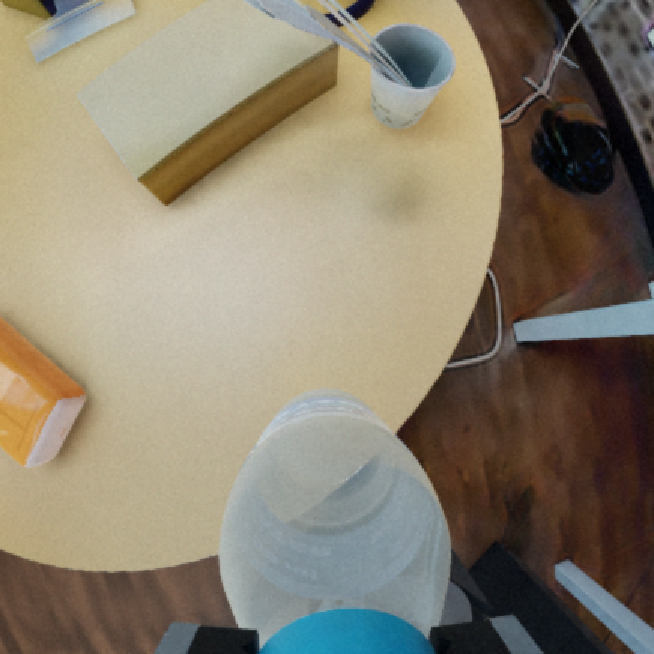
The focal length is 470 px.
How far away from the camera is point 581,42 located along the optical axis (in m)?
1.214

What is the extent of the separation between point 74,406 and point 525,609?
0.994m

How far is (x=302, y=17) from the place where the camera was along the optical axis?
0.266 metres

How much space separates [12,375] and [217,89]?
325 mm

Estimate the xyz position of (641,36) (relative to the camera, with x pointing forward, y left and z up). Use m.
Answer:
(0.955, -0.902, 0.826)

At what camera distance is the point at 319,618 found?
0.061m

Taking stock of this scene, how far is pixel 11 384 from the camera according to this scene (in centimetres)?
37.3

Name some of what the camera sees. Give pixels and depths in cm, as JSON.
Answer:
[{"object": "brown box", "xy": [325, 65], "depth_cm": 40.8}, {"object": "large clip", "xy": [66, 29], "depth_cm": 44.8}]

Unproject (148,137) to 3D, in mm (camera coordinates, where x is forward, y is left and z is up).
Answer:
(371, 157, 167)

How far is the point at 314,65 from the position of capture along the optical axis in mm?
396

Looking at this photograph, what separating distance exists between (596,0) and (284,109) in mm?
1282

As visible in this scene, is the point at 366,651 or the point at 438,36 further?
the point at 438,36

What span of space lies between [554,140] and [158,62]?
1.222m

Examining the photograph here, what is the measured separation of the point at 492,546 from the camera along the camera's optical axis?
117.2cm

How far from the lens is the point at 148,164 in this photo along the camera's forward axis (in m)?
0.369

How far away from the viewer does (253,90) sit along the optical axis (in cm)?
37.4

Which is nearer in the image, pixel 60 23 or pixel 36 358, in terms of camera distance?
pixel 36 358

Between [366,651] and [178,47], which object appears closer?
[366,651]
